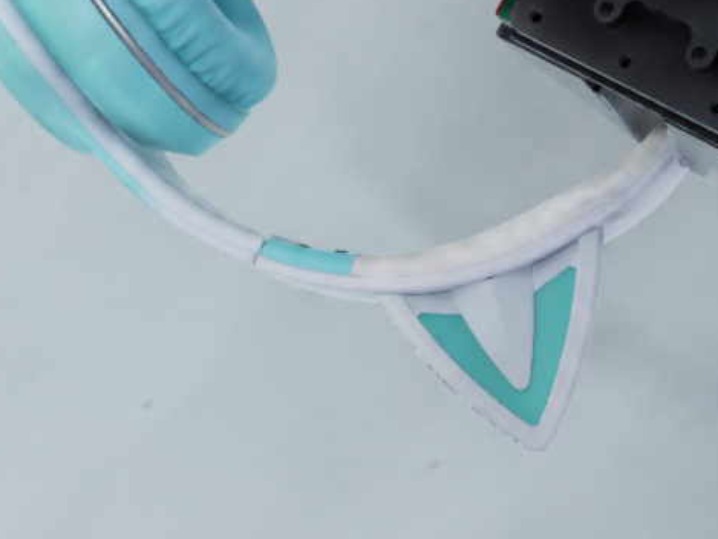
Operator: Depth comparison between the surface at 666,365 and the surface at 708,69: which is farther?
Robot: surface at 666,365
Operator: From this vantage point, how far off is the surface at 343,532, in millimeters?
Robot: 586
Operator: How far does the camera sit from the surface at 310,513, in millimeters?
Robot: 591
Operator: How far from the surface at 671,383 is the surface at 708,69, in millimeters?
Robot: 191
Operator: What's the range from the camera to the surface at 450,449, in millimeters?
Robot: 593
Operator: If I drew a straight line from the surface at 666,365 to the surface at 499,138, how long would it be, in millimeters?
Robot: 93
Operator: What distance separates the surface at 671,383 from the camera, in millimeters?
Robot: 590
